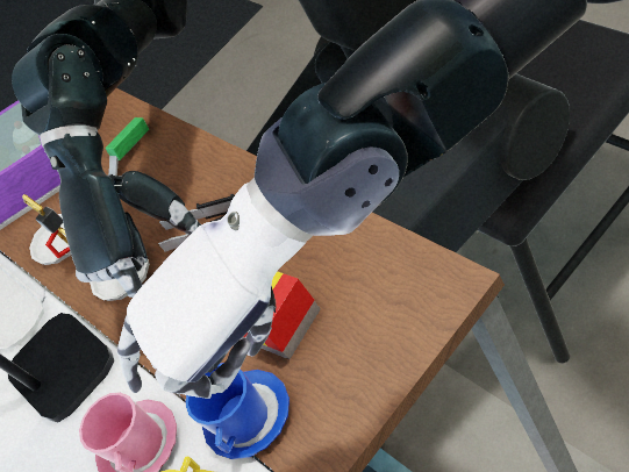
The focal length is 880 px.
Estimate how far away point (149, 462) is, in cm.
86.6
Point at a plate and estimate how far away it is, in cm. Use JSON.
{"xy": [43, 248], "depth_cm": 110.8}
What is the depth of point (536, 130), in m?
1.195
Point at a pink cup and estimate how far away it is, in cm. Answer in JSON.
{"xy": [136, 430], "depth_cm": 83.3}
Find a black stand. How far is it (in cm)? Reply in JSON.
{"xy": [59, 388], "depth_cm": 95.6}
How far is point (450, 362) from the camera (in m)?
1.677
